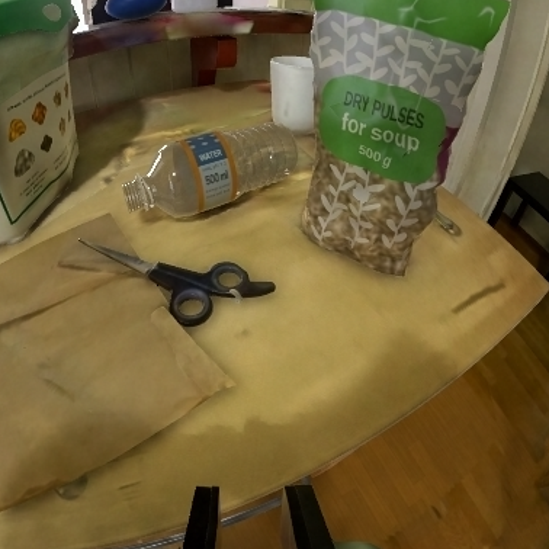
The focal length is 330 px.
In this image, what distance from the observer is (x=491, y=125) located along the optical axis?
1201 millimetres

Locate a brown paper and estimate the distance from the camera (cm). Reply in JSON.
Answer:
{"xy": [61, 387], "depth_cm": 16.5}

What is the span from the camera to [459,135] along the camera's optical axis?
4.550 feet

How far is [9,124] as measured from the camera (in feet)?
0.625

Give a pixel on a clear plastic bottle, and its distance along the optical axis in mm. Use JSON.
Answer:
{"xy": [220, 179], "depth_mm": 256}

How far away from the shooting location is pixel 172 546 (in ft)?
2.315

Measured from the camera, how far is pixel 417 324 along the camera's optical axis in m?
0.224

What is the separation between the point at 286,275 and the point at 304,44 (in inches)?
27.81

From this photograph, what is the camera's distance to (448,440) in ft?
3.258

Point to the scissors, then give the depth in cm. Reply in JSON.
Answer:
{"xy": [199, 286], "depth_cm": 22.4}

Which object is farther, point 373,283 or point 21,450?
point 373,283

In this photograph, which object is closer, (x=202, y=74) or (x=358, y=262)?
(x=358, y=262)

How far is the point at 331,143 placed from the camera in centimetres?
20.7

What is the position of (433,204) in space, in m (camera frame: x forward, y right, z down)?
(0.203, 0.108, -0.047)

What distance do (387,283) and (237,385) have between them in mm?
139

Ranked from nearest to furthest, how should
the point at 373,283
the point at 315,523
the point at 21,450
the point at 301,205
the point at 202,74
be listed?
the point at 315,523 < the point at 21,450 < the point at 373,283 < the point at 301,205 < the point at 202,74

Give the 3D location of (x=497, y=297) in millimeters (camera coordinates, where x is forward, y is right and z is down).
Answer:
(249, 198, 19)

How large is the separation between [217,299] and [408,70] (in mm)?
195

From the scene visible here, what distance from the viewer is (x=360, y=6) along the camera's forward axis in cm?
14.9

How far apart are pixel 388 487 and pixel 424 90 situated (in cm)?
110.7
